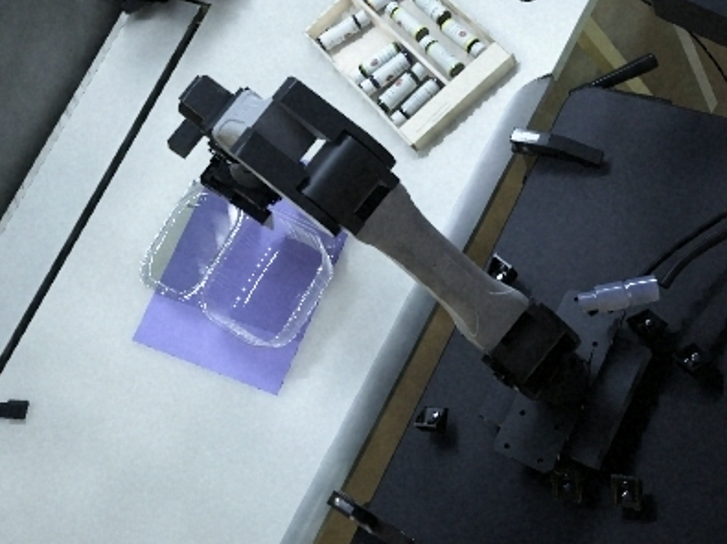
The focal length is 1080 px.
1. Distance from camera to pixel (x=256, y=37) minus distance to pixel (x=534, y=151): what is it?
A) 1.1ft
B) 1.6ft
A
2. Which of pixel (x=87, y=324) and pixel (x=632, y=476) is the camera farther from?
A) pixel (x=87, y=324)
B) pixel (x=632, y=476)
A
3. Checking: how far is pixel (x=286, y=188) from my camera right now?
A) 1.7ft
B) 3.2ft
B
4. Measure pixel (x=87, y=324) to pixel (x=321, y=346), straight line.
A) 2.7ft
B) 0.6ft
C) 1.3ft
C
